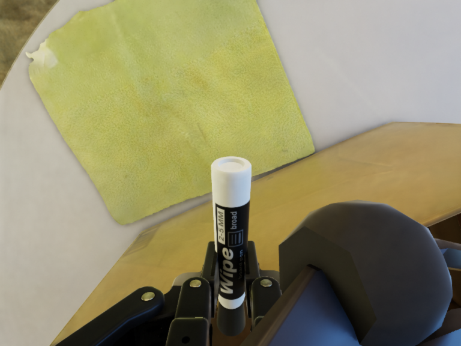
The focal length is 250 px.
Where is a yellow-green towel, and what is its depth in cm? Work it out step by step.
Pixel: (155, 137)
Edge pixels: (61, 134), (276, 51)
Apparent size = √((276 - 61)² + (134 - 51)²) = 230 px
Real size ≈ 36.4 cm
Depth = focal length × real size / apparent size = 250 × 36.4 / 230 = 39.6 cm
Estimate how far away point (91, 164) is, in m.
0.413
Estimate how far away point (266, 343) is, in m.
0.021
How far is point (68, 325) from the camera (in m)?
0.238
